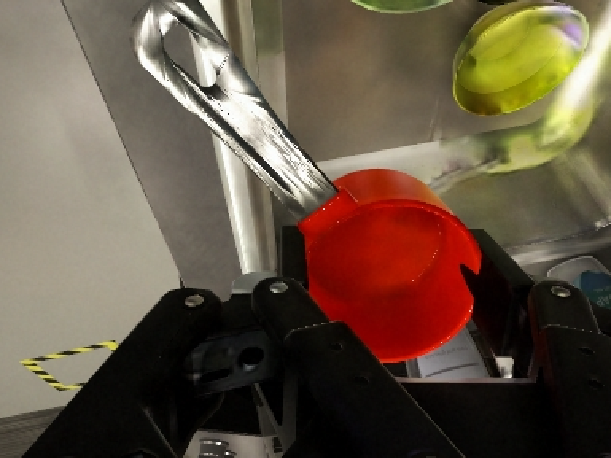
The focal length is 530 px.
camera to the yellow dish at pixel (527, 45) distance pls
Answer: The depth is 501 mm.
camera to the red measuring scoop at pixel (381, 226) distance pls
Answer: The depth is 179 mm.
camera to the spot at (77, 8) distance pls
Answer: The depth is 248 mm.
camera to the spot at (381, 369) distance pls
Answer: The depth is 87 mm.
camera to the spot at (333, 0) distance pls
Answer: The depth is 425 mm.
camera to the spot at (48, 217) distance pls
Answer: The depth is 1669 mm.
